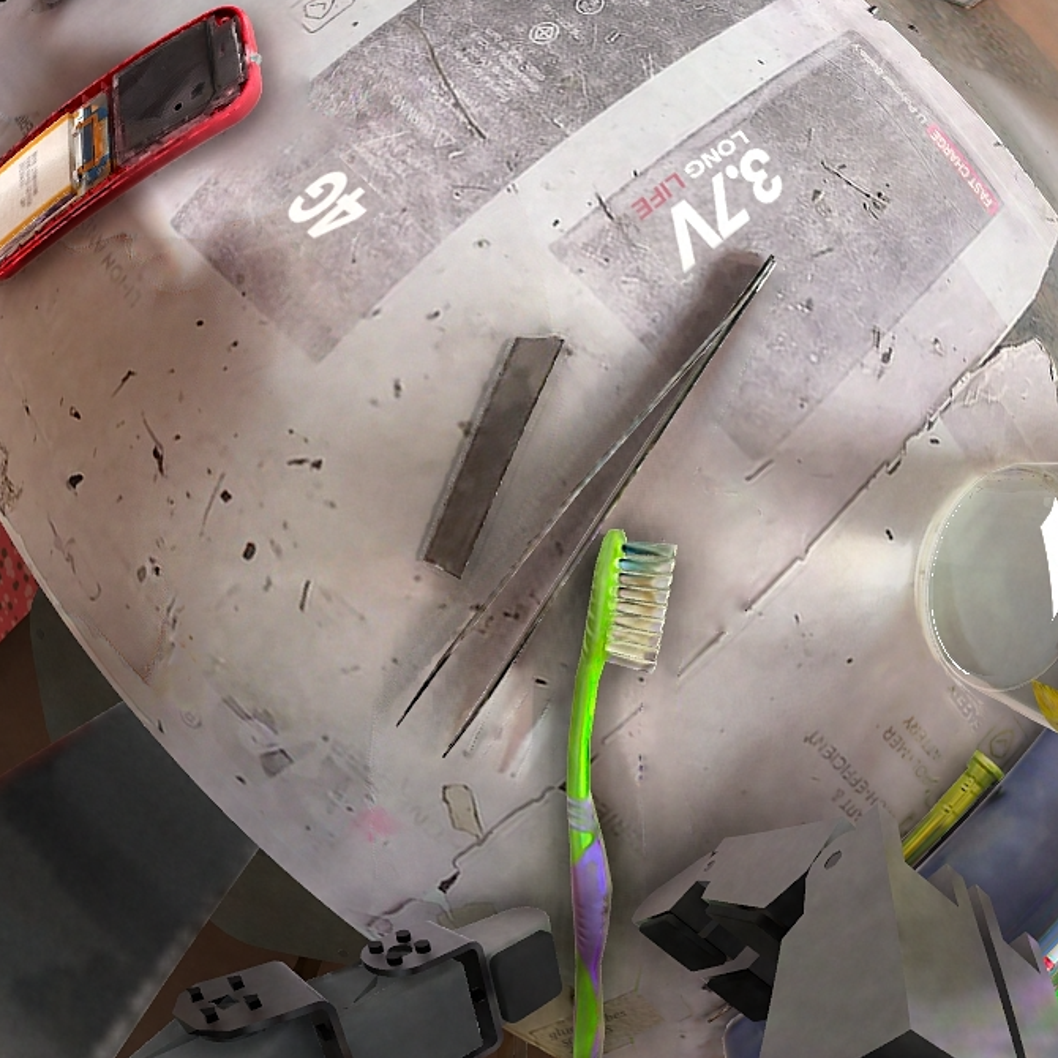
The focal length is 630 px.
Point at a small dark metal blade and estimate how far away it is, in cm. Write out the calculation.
Position in the image: (498, 453)
Edges: (439, 568), (540, 337)
Apparent size = √((540 - 439)² + (568 - 337)²) = 252 px
Real size ≈ 5.9 cm
Depth = focal length · real size / apparent size = 630 · 5.9 / 252 = 14.8 cm
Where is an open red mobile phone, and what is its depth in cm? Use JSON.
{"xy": [73, 182], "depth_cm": 11.7}
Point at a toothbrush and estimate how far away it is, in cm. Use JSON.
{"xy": [624, 635], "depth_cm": 13.8}
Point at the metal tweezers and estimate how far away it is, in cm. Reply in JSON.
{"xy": [755, 285], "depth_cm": 13.8}
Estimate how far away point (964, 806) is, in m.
0.153
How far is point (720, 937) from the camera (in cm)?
13.1
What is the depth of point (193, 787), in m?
0.328
